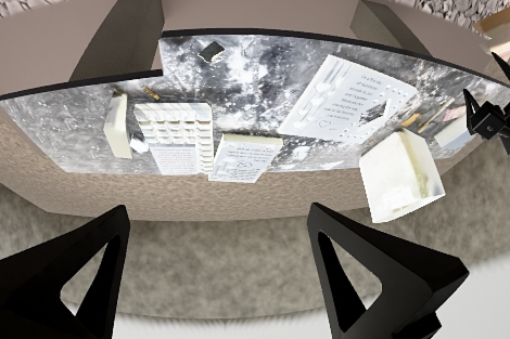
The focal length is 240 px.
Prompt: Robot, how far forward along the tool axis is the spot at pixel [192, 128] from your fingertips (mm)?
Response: About 411 millimeters.

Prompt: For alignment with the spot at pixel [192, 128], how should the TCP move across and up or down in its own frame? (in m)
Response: Move 0.051 meters to the left and 0.116 meters down.

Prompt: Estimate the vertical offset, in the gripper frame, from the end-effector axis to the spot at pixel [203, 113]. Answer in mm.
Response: It's 74 millimeters down.

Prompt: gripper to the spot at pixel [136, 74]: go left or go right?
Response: Left, that's it.

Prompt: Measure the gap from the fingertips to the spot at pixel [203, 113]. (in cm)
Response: Roughly 39.5 centimeters.

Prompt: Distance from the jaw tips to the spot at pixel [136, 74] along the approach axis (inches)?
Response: 14.9 inches in the pointing direction.

